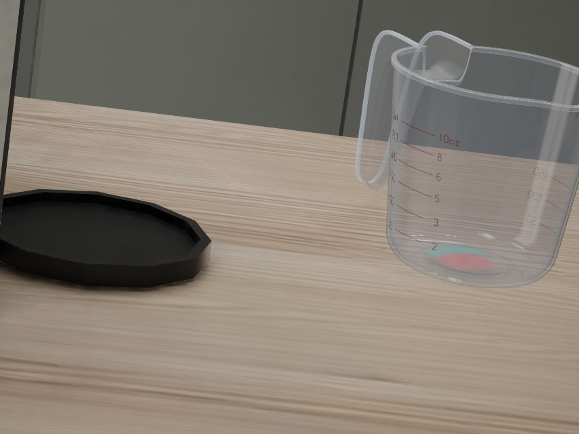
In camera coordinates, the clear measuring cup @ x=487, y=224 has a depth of 102.5 cm.
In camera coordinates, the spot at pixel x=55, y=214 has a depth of 104.0 cm.
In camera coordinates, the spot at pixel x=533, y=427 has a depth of 89.9 cm.
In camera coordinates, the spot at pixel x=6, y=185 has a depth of 109.1 cm.
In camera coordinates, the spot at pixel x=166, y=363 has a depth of 90.8 cm.
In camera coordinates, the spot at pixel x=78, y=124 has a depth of 120.4 cm.
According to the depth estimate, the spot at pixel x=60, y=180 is 111.0 cm from the camera.
